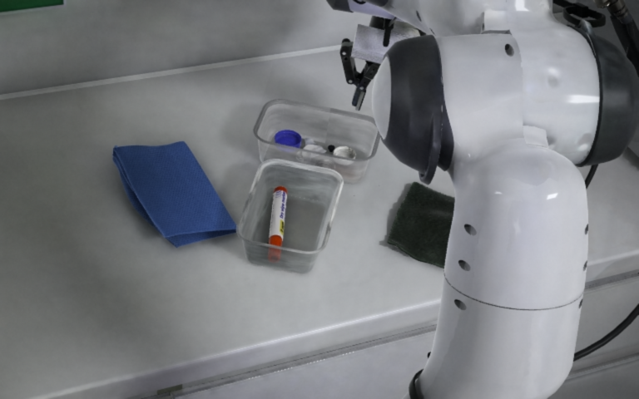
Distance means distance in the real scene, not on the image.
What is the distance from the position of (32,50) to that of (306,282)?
0.557 metres

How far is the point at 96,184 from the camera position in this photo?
57.72 inches

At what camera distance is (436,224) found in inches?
56.64

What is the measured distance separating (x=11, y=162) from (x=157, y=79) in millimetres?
288

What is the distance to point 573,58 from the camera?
2.762 ft

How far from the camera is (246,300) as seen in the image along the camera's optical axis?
1.327 meters

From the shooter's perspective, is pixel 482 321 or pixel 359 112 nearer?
pixel 482 321

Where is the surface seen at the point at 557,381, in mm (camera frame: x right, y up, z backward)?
(185, -142, -834)

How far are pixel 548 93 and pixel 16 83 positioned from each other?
99.3 cm

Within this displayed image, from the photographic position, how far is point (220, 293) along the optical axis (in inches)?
52.44

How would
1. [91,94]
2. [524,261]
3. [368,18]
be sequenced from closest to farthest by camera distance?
[524,261], [91,94], [368,18]

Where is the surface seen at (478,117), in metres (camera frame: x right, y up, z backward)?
(0.122, 0.063, -0.823)

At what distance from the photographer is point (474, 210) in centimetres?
79.9

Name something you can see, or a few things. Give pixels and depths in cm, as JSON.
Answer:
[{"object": "dry wipe marker", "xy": [279, 215], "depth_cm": 142.3}, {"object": "blue cloth", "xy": [173, 203], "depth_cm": 142.0}, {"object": "clear plastic container", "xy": [313, 184], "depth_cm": 146.6}]

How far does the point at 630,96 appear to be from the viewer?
33.07 inches

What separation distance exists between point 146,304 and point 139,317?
0.077 ft

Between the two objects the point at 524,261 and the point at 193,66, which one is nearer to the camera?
the point at 524,261

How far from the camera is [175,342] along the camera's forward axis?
126.6cm
